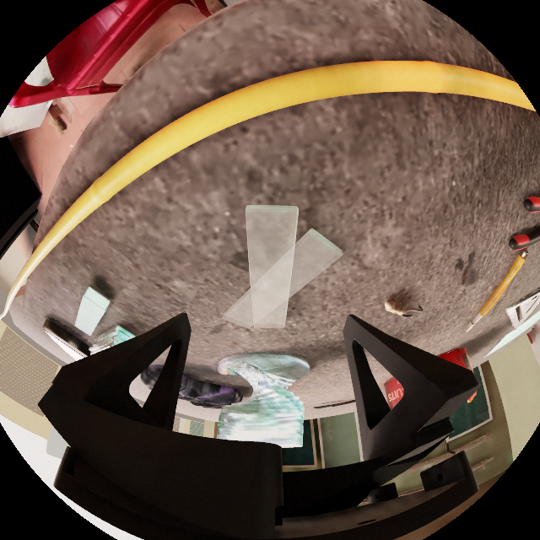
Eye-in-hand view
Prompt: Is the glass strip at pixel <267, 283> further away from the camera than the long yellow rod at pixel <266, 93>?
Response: yes

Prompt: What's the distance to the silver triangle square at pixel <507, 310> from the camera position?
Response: around 22.2 cm

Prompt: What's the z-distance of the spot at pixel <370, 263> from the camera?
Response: around 14.9 cm

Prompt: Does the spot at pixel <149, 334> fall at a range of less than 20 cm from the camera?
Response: yes

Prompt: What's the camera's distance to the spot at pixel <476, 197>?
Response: around 10.0 cm

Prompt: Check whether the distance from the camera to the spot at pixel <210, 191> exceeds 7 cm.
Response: yes

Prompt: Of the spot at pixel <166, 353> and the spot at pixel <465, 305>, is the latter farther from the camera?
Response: no

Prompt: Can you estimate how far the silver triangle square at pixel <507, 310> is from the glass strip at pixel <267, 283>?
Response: around 47.2 cm

